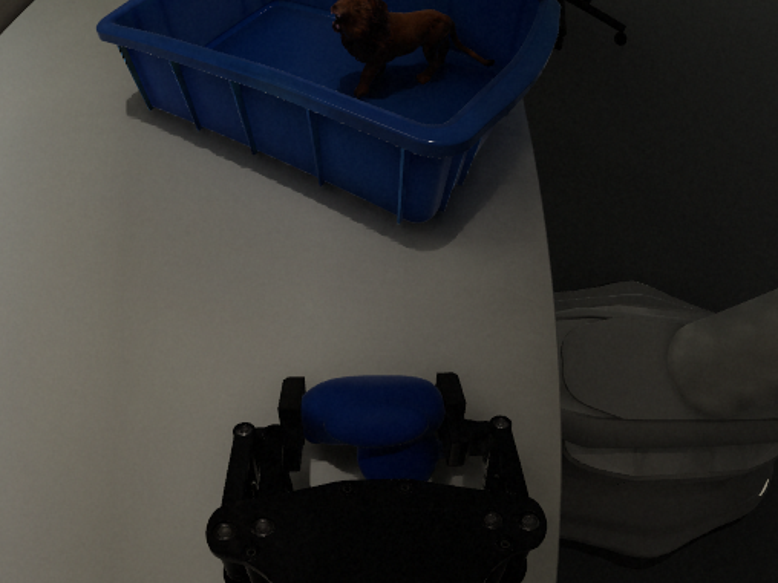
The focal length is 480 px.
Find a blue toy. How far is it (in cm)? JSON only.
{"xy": [386, 439], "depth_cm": 14.4}
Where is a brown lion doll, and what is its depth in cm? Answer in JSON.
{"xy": [365, 37], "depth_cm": 24.8}
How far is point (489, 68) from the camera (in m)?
0.307
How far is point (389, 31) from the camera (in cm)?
24.7
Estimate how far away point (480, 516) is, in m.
0.113
